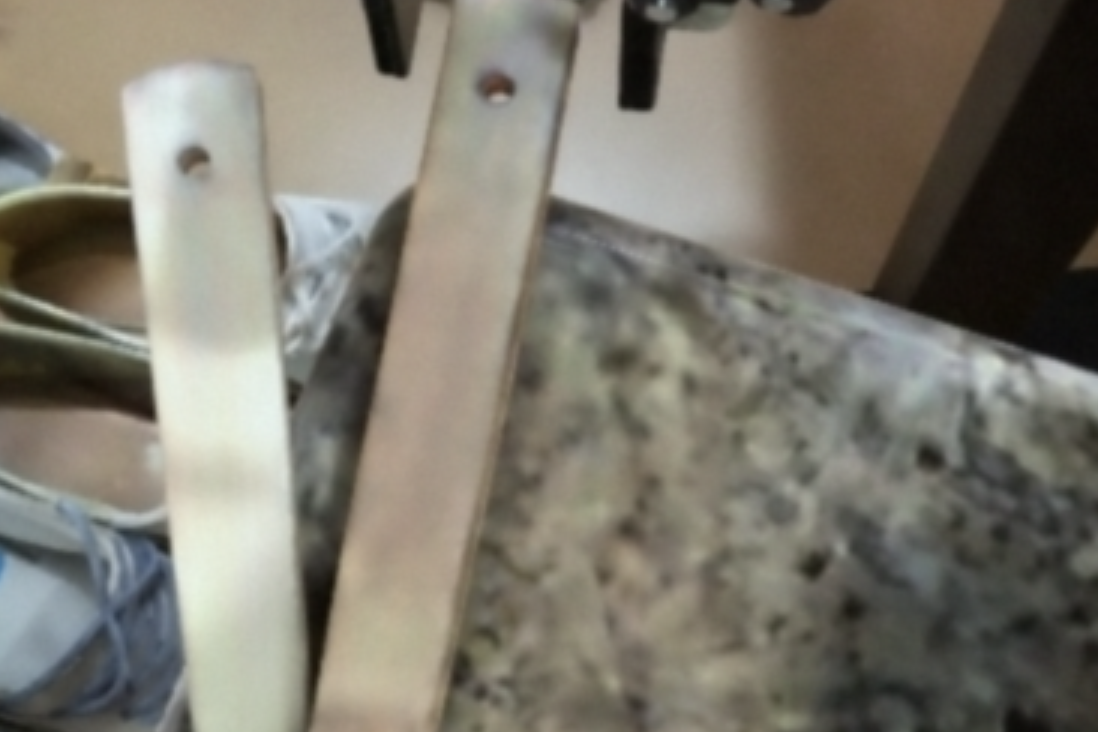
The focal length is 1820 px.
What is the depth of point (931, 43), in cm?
126.3
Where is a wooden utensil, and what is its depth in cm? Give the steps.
Pixel: (217, 427)
Opposite edges: (171, 551), (299, 540)
Apparent size = sqrt((299 - 171)^2 + (551 - 540)^2) = 128 px
Physical size: about 2.3 cm
Depth = focal length * physical size / apparent size = 1820 * 2.3 / 128 = 32.7 cm
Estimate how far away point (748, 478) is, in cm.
33.0
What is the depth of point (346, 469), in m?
0.338
